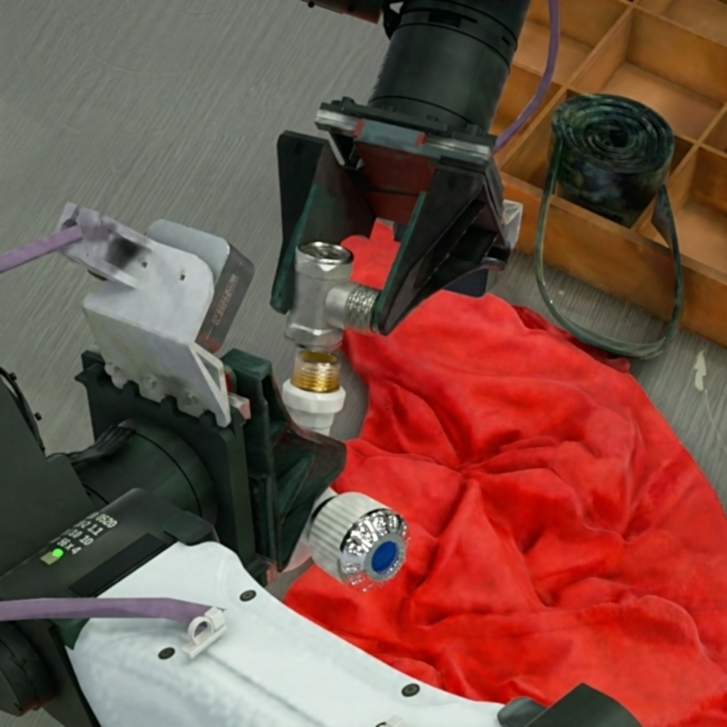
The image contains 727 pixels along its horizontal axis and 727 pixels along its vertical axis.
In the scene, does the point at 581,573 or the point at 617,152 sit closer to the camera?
the point at 581,573

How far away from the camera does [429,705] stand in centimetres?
62.8

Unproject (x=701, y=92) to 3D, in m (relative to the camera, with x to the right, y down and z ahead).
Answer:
(0.208, -0.167, 1.343)

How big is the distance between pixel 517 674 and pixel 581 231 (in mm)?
288

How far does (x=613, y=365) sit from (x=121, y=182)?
31.1 centimetres

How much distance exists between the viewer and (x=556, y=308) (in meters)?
1.20

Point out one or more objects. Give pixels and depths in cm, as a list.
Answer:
- metal pipe fitting [317,266]: 92.8 cm

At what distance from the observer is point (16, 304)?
1.23 meters

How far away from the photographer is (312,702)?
642mm

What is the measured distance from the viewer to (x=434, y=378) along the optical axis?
3.770ft

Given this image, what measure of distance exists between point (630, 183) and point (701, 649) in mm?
281

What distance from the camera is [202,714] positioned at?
0.67 meters

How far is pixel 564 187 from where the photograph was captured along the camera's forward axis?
1.23 metres

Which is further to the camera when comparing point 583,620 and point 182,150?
point 182,150

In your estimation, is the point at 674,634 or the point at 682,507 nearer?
the point at 674,634

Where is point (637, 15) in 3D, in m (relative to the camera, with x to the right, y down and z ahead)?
(0.167, -0.212, 1.330)

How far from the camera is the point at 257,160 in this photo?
130.2 cm

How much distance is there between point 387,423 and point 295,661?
0.50 m
